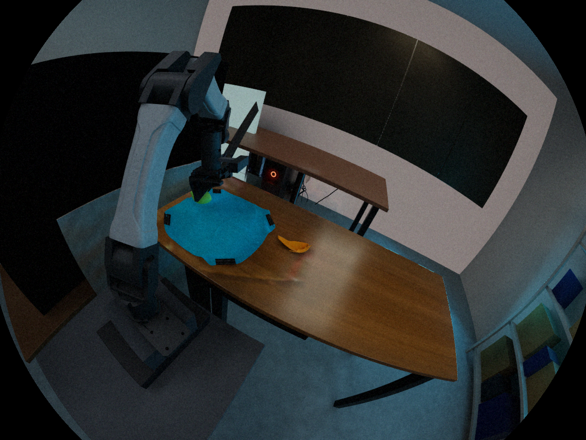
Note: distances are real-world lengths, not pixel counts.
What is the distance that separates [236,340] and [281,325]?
0.116 m

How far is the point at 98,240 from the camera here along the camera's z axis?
1.326 ft

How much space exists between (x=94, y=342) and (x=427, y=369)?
0.832m

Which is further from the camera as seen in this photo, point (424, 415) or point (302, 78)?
point (302, 78)

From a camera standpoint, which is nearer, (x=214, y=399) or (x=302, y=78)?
(x=214, y=399)

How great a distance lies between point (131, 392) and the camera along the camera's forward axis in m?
0.235

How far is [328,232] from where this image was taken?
2.420 ft

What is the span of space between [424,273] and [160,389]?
0.912 meters

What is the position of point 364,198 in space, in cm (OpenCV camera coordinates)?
(39.2, -12.0, 110.7)

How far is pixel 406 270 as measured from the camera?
68.4 cm

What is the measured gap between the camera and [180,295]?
431mm

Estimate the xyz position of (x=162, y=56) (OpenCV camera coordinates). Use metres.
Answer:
(-0.428, -0.536, 0.443)

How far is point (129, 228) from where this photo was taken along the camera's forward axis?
0.218 m

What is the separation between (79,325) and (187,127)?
0.812m

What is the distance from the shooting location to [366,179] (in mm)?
1366

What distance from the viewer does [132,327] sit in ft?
0.870

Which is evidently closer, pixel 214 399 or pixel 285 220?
pixel 214 399
